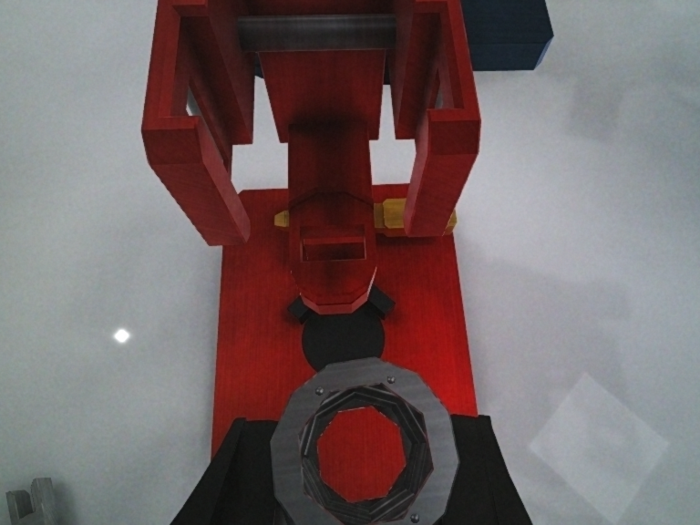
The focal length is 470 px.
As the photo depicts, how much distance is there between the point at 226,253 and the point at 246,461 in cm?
16.2

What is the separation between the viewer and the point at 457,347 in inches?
8.86

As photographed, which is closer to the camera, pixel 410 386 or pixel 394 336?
pixel 410 386

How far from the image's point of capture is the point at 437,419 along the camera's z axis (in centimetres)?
6.9

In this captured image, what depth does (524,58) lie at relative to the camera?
0.12 metres

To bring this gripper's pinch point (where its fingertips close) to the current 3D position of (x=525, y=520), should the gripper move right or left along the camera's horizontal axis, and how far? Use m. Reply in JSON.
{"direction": "right", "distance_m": 0.029}

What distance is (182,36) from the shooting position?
0.07 m

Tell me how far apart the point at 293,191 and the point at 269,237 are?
127mm

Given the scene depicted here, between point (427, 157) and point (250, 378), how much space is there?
0.601 feet

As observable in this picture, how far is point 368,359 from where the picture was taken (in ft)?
0.24

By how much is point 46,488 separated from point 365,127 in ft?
0.68

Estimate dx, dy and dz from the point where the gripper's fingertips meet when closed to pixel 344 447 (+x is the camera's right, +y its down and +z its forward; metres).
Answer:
(-0.005, 0.040, 0.101)

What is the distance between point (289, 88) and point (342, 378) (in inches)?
3.05

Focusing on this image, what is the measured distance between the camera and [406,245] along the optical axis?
24.5 centimetres

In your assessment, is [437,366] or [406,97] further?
[437,366]

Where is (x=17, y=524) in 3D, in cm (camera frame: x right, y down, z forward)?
(-13.7, 10.8, 20.2)

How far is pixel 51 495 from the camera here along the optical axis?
0.698 feet

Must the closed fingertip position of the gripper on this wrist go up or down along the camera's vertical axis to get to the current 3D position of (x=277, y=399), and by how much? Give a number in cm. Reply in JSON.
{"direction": "down", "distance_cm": 2.0}

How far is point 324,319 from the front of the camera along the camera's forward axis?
23.1 cm

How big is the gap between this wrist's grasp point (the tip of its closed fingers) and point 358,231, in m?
0.05

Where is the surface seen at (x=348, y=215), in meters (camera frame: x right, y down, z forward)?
(0.000, -0.012, 0.124)

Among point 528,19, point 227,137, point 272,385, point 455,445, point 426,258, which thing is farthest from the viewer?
point 426,258

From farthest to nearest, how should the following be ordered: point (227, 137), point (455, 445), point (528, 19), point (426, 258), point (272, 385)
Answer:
point (426, 258) → point (272, 385) → point (528, 19) → point (227, 137) → point (455, 445)

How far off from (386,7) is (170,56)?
52 mm

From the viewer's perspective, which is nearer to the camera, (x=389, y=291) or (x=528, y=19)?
(x=528, y=19)

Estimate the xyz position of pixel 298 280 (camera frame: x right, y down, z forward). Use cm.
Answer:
(-1.3, 0.4, 11.7)

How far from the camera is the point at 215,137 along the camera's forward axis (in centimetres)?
8.4
